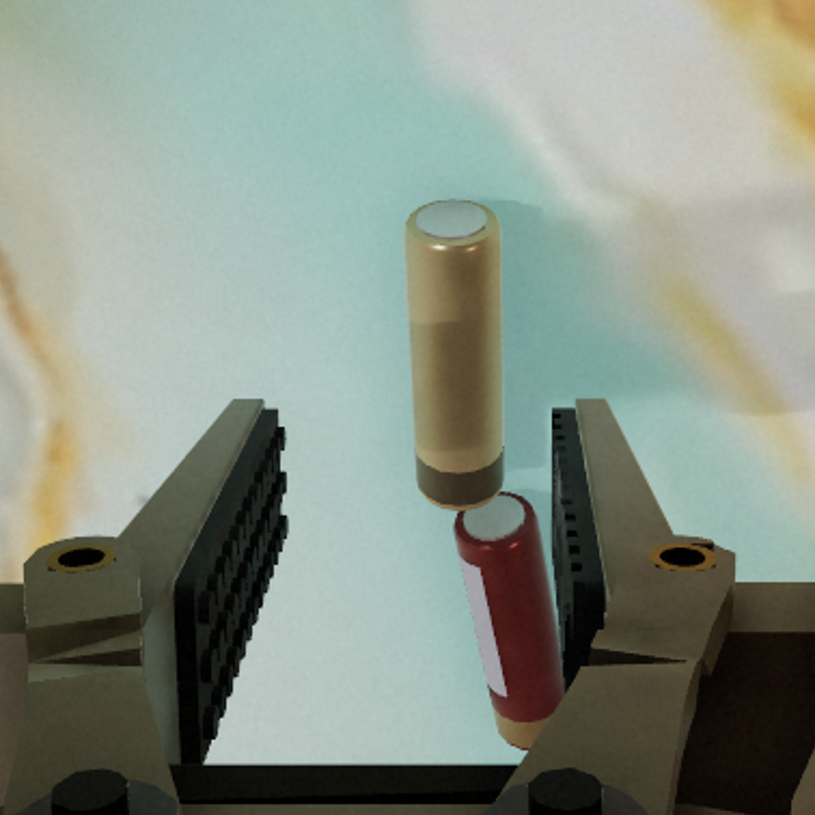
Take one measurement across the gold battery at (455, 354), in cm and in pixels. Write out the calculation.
True size ≈ 1.3 cm
Edges: (410, 355), (502, 354)
Size in the image = √((502 - 410)² + (355 - 354)²) = 92 px
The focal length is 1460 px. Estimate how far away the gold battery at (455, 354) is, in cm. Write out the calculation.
Depth = focal length · true size / size in the image = 1460 · 1.3 / 92 = 20.6 cm
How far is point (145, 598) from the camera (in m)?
0.131
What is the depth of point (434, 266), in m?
0.202
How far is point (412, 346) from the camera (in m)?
0.213
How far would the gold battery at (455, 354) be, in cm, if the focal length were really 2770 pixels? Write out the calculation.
Depth = focal length · true size / size in the image = 2770 · 1.3 / 92 = 39.1 cm
